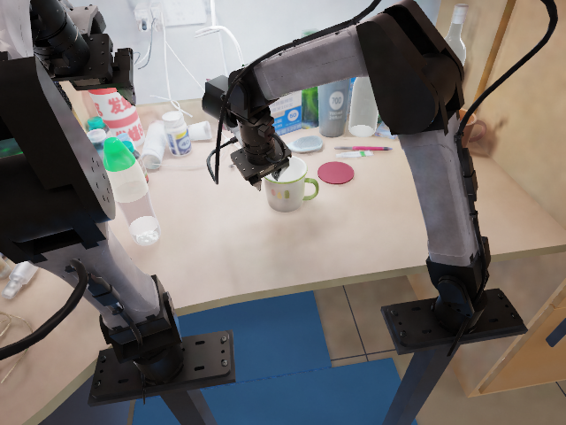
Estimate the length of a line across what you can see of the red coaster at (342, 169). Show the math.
Actual span ≈ 9.0 cm
Edges: (317, 173), (354, 173)
Span in the image = 354 - 317 = 37 px
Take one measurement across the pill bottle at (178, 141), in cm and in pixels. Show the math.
Actual span ≈ 8.4 cm
Edges: (175, 126), (181, 156)
Span in the image = sqrt((181 - 175)^2 + (156 - 126)^2) = 31 px
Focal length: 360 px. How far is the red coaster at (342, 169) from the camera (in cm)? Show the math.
Depth = focal length * actual span / span in the image = 360 * 9.0 / 37 = 87.6 cm
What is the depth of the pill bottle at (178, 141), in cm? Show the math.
Depth = focal length * actual span / span in the image = 360 * 8.4 / 31 = 97.5 cm
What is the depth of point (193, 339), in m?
0.565
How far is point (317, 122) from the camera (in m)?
1.045
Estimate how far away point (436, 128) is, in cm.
38.5
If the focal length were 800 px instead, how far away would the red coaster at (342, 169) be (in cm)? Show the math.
Depth = focal length * actual span / span in the image = 800 * 9.0 / 37 = 194.6 cm
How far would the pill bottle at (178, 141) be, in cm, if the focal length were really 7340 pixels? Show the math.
Depth = focal length * actual span / span in the image = 7340 * 8.4 / 31 = 1988.9 cm
